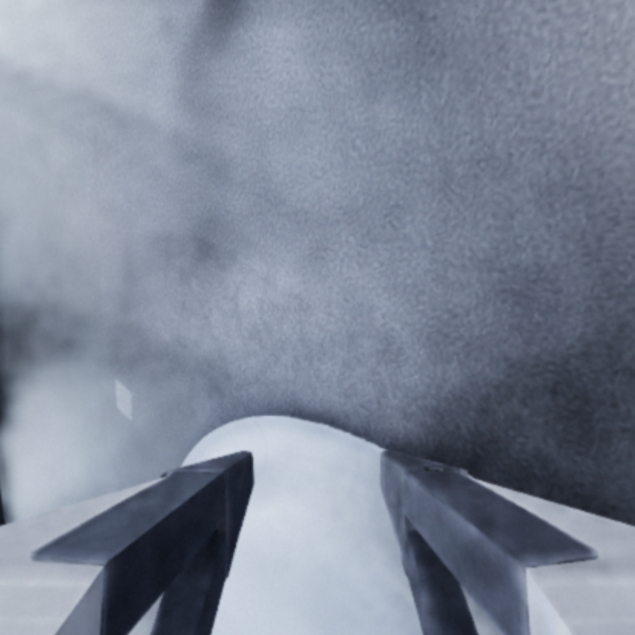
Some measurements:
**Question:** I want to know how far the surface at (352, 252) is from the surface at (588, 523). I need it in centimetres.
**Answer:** 9.1 cm.

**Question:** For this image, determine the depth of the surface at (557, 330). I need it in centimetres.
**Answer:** 10.2 cm.

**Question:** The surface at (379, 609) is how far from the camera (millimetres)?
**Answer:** 130 mm.

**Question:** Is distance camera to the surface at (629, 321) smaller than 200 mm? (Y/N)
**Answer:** Y.

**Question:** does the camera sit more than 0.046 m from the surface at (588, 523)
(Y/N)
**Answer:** Y.

